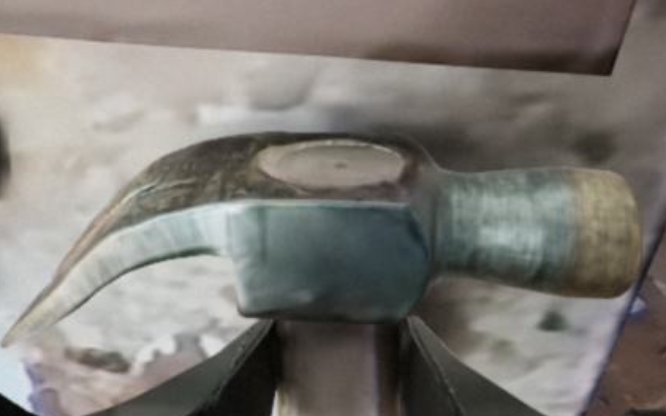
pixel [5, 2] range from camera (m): 0.10
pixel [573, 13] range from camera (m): 0.09
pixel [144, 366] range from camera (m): 0.21
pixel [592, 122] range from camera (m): 0.15
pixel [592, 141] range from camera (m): 0.15
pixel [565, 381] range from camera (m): 0.20
